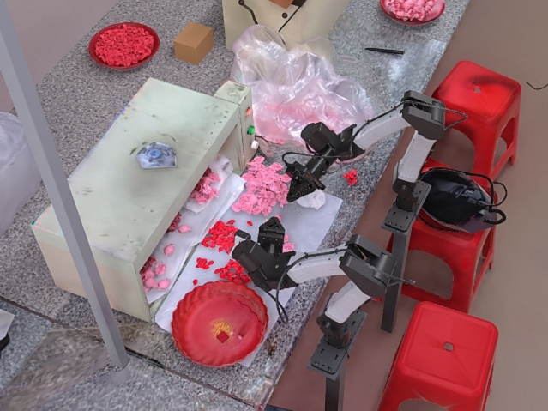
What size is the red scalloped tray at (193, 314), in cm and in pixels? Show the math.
Real size ≈ 24.8 cm
Opposite edges: (186, 356), (253, 289)
Apparent size = √((253 - 186)² + (356 - 289)²) = 95 px
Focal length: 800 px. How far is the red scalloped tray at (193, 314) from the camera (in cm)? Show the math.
Depth = focal length · real size / apparent size = 800 · 24.8 / 95 = 208.8 cm
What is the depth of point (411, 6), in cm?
295.4
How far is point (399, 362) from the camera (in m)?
2.35
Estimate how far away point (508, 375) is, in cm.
283.6
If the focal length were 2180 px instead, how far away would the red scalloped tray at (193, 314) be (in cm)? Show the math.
Depth = focal length · real size / apparent size = 2180 · 24.8 / 95 = 569.1 cm
